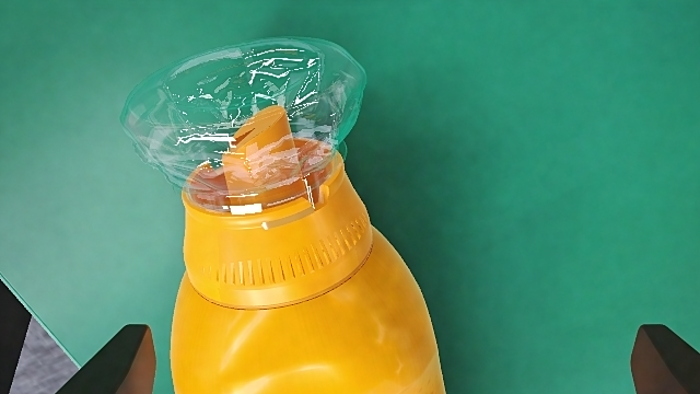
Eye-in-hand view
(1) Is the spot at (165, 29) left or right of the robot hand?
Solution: Left.
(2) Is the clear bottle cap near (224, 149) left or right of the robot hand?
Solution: Left.
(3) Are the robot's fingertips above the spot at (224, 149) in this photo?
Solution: No.
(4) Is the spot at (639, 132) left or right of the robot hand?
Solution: Right.
